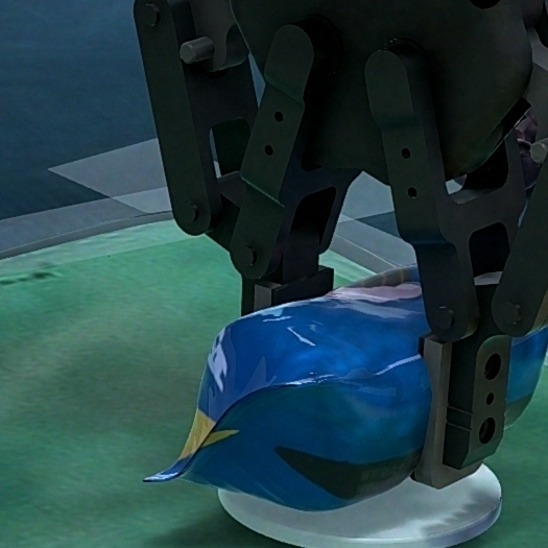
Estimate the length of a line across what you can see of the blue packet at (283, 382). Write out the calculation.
Physical size ~ 4.8 cm
Edges: (260, 310), (324, 511)
Size in the image = sqrt((324 - 260)**2 + (511 - 310)**2) = 211 px
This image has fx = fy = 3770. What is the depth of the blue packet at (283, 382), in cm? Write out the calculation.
Distance = focal length * physical size / size in the image = 3770 * 4.8 / 211 = 85.8 cm
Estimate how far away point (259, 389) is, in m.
0.835
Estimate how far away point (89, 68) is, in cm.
123.7
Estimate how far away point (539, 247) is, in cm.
83.6
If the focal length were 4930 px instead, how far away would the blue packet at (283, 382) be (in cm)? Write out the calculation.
Distance = focal length * physical size / size in the image = 4930 * 4.8 / 211 = 112.2 cm
